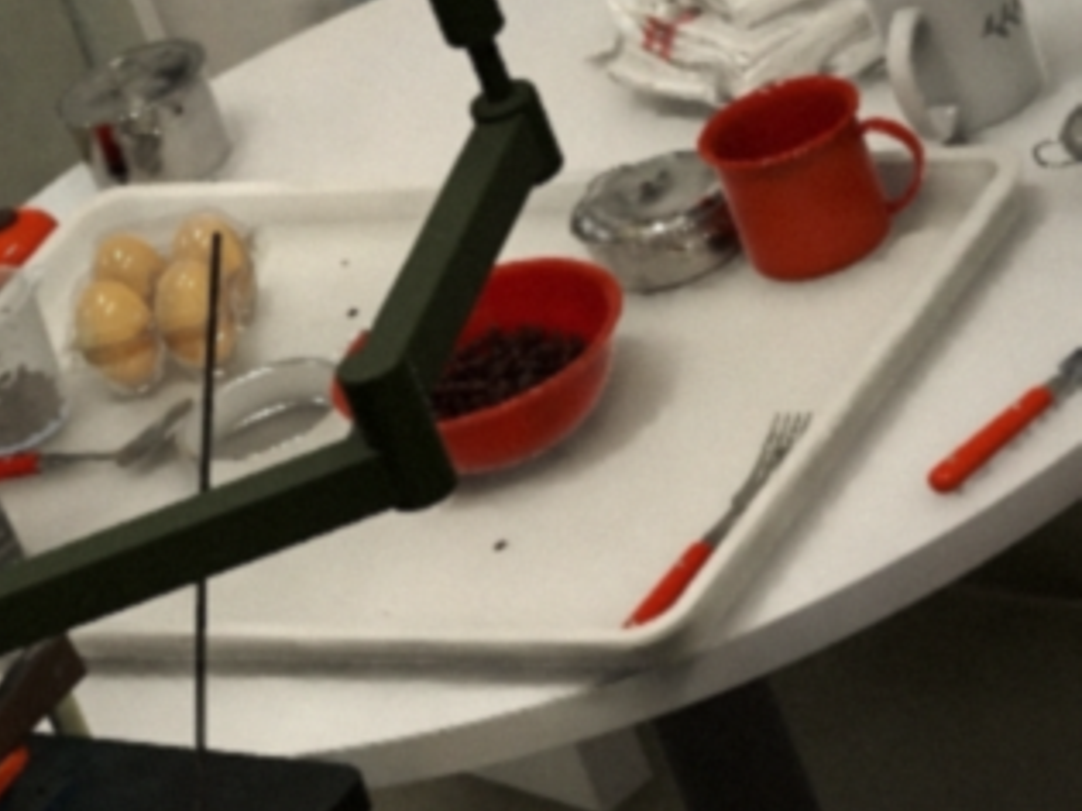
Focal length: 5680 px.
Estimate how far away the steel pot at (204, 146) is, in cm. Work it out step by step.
Real size ~ 8.9 cm
Edge pixels: (89, 176), (222, 117)
Apparent size = sqrt((222 - 89)**2 + (176 - 117)**2) = 145 px
Distance from the camera = focal length * real size / apparent size = 5680 * 8.9 / 145 = 348.6 cm
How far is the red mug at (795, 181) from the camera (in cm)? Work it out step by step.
Real size ~ 10.3 cm
Edge pixels: (732, 211), (906, 129)
Apparent size = sqrt((906 - 732)**2 + (211 - 129)**2) = 192 px
Distance from the camera = focal length * real size / apparent size = 5680 * 10.3 / 192 = 304.7 cm
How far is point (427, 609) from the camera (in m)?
2.915
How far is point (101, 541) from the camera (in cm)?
212.8
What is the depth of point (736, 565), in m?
2.815
